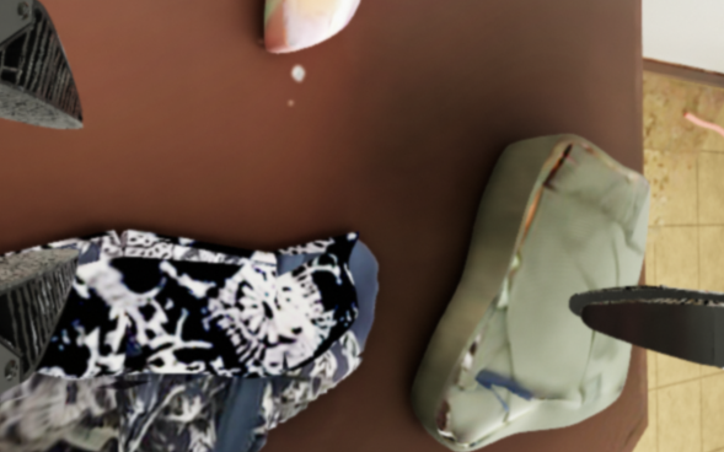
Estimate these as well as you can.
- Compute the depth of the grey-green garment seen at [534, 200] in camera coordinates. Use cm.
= 51.0
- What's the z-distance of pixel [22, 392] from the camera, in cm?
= 32.6
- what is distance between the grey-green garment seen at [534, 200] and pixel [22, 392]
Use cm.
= 39.8
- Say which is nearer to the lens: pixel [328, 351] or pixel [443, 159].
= pixel [328, 351]
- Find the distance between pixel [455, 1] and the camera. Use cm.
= 53.6
